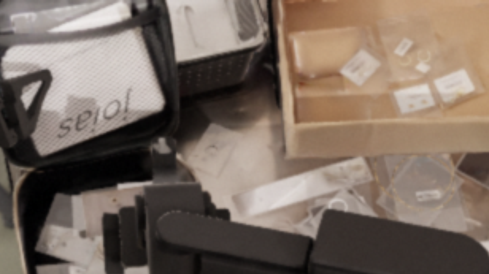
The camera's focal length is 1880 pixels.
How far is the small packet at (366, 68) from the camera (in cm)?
222.5
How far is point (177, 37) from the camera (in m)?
2.310
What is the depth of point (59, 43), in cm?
212.1
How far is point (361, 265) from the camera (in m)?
1.751
